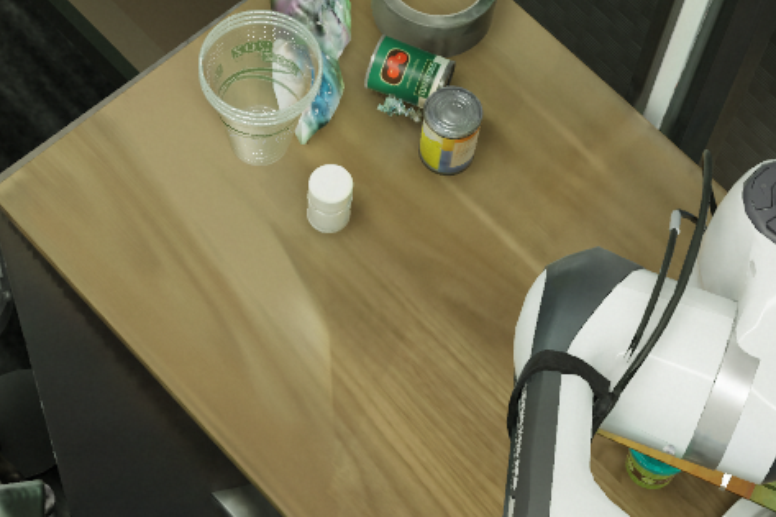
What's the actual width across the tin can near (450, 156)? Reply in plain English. A grasp on the tin can near (450, 156) requires a jaw opening of about 5 cm.
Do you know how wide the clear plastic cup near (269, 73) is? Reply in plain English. Edge to edge, the clear plastic cup near (269, 73) spans 10 cm.
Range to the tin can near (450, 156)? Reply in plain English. The tin can near (450, 156) sits 158 cm from the camera.
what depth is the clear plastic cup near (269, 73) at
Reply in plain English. Measured from the camera, the clear plastic cup near (269, 73) is 158 cm away.
